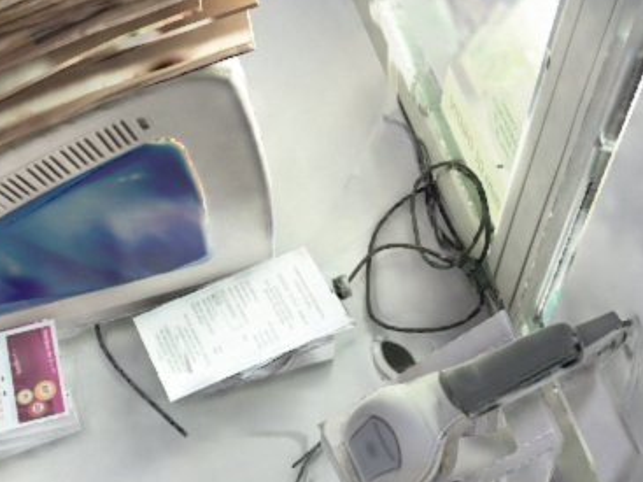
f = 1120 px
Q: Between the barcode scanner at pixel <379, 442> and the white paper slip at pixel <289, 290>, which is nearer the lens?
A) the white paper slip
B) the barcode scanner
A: B
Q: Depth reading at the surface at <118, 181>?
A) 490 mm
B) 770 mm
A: B
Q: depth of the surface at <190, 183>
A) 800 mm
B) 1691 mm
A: A
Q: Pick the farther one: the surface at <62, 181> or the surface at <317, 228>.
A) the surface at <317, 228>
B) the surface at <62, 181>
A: A
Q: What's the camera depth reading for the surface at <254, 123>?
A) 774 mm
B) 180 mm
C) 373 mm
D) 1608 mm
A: A
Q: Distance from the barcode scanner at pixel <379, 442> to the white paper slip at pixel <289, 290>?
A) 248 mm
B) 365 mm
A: A
